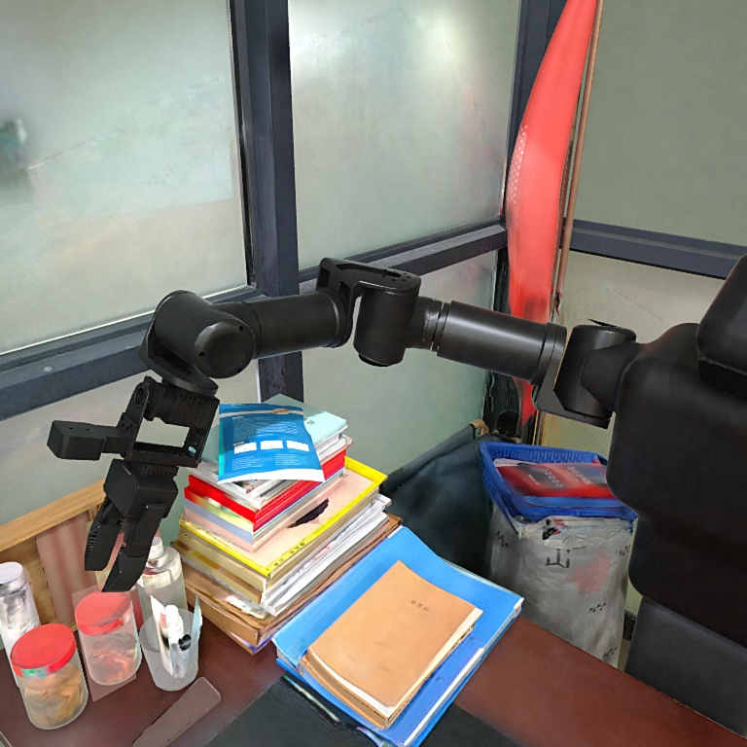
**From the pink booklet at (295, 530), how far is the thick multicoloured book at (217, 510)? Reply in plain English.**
Measured point to point, the pink booklet at (295, 530) and the thick multicoloured book at (217, 510) are 12.2 cm apart.

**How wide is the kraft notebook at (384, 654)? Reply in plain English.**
The kraft notebook at (384, 654) is roughly 14.6 cm across.

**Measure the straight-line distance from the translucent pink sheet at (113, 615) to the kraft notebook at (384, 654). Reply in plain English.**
The straight-line distance between the translucent pink sheet at (113, 615) and the kraft notebook at (384, 654) is 35.3 cm.

